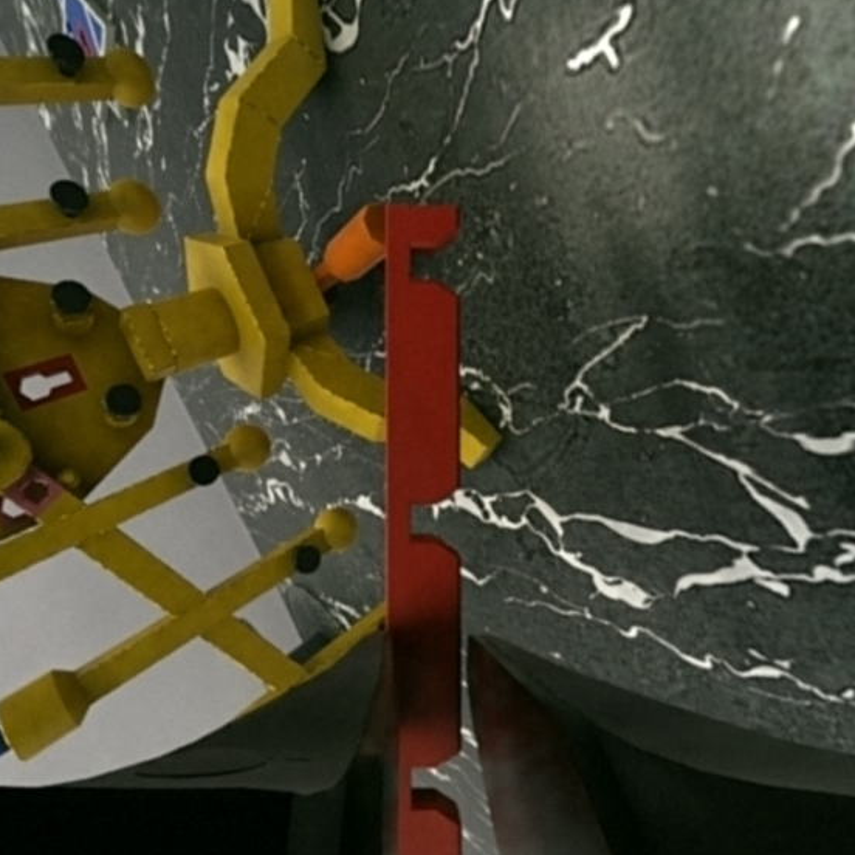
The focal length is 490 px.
<question>how far ahead along the gripper direction is the yellow toy stand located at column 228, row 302
[1] 226mm
[2] 82mm
[3] 115mm
[4] 161mm</question>
<answer>3</answer>
<question>In the direction the gripper is pointing, how far off is the yellow toy structure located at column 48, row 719?
[1] 21mm
[2] 5mm
[3] 2mm
[4] 10mm</question>
<answer>1</answer>
<question>how much to move the arm left or right and up or down so it lines up with the yellow toy stand
[1] 66mm right, 34mm down
[2] 66mm right, 34mm up
[3] 66mm left, 34mm down
[4] 66mm left, 34mm up</question>
<answer>4</answer>
